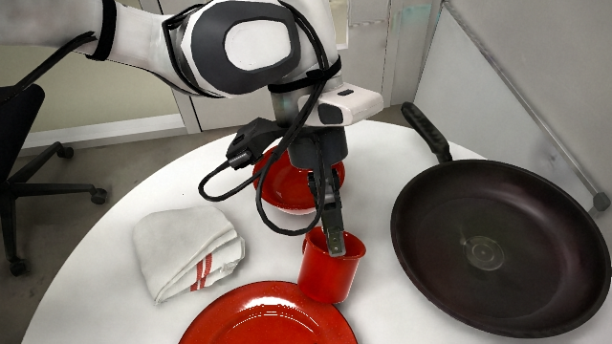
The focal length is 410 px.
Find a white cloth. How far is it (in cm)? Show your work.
Position in the image: (175, 262)
Edge pixels: (139, 264), (234, 229)
Apparent size = √((234 - 139)² + (264 - 229)²) = 101 px
Physical size ≈ 16.4 cm
Distance from the camera = focal length · physical size / apparent size = 410 · 16.4 / 101 = 66.6 cm
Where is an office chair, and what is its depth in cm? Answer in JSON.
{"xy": [15, 122], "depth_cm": 139.8}
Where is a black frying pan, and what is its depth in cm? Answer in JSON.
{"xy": [516, 264], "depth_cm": 64.7}
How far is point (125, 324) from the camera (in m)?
0.622
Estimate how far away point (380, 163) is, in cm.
81.1
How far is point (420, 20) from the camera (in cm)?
173.6
